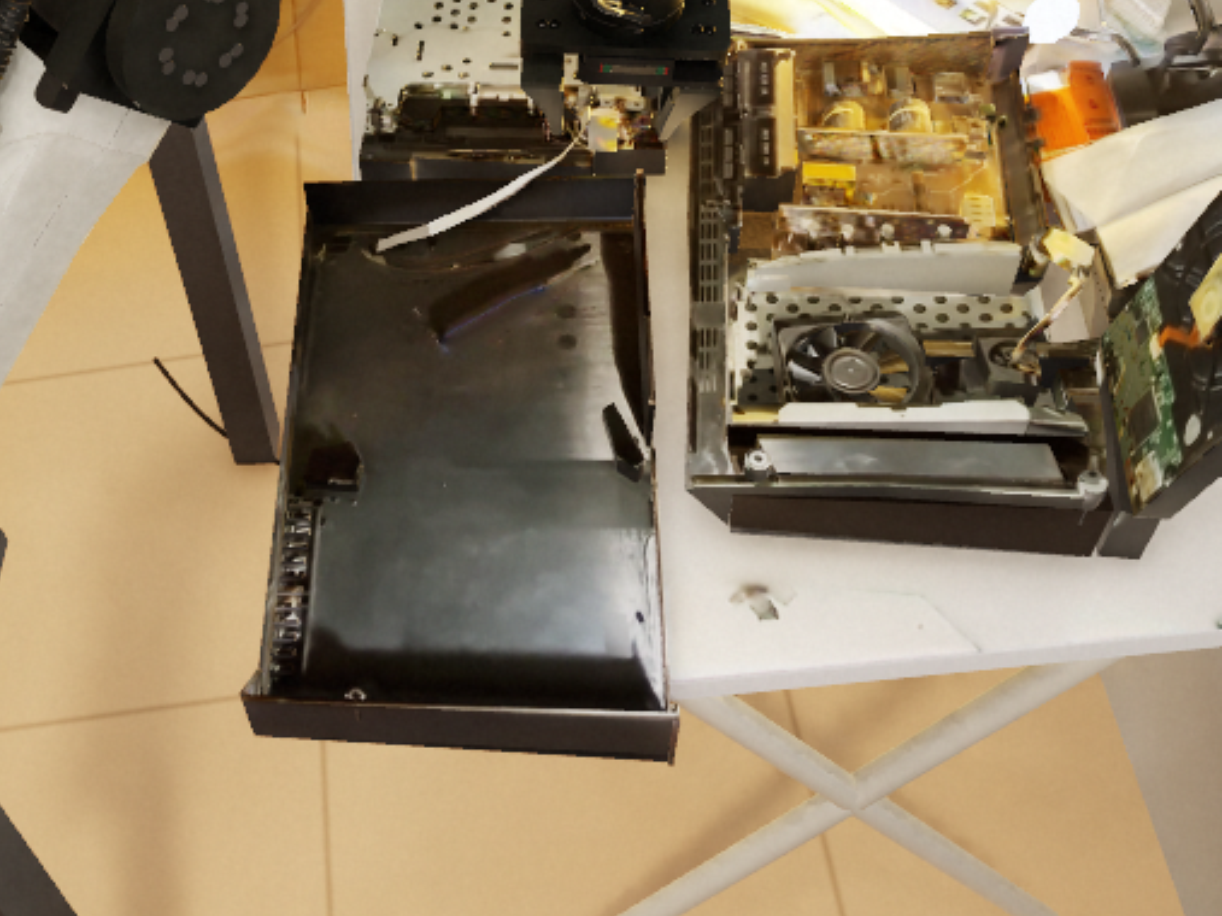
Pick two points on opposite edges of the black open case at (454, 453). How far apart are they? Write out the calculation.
True size ~ 18.4 cm
Opposite edges: (282, 441), (655, 467)
Size in pixels = sqrt((655 - 282)**2 + (467 - 441)**2) = 374 px
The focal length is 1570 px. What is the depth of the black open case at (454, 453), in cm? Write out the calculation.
Distance = focal length * true size / size in pixels = 1570 * 18.4 / 374 = 77.2 cm
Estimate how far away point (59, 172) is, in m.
0.541
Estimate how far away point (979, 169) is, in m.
0.840
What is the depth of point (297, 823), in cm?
134.5
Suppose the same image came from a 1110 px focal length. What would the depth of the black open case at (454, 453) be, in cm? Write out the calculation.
Distance = focal length * true size / size in pixels = 1110 * 18.4 / 374 = 54.6 cm
